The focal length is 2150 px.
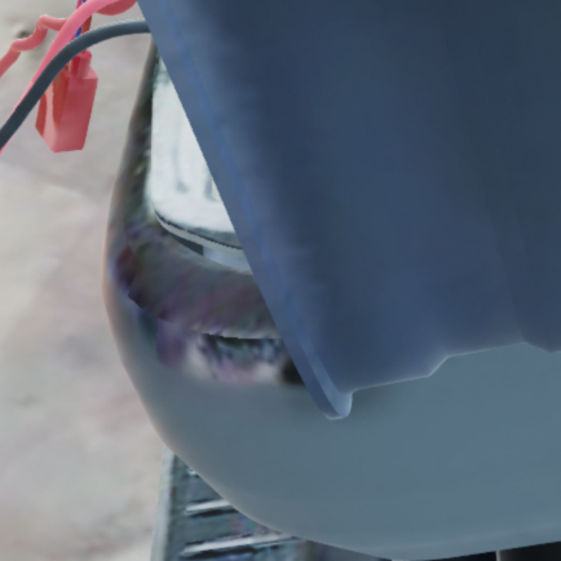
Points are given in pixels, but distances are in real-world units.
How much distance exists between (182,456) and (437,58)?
182mm

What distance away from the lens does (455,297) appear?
37.7 centimetres

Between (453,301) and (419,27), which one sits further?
(453,301)

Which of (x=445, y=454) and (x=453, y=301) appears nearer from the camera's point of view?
(x=453, y=301)

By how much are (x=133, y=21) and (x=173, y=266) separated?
0.246ft

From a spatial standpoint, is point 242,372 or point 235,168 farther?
point 242,372

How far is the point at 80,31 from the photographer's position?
0.558m

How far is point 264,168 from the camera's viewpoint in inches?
13.64

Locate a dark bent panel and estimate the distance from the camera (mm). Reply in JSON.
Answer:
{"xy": [440, 114], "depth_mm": 342}

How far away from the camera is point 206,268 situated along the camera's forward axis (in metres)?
0.458

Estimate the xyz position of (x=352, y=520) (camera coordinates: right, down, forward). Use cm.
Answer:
(1.6, 5.4, 48.8)

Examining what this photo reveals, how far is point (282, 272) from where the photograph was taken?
1.194 ft

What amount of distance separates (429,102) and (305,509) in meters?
0.169

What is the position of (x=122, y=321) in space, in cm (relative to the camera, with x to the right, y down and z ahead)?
(-3.5, 0.9, 47.4)

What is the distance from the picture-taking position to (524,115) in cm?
34.0

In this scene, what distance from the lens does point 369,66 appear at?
333 mm

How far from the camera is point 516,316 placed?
38.3cm

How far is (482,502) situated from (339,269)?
130 millimetres
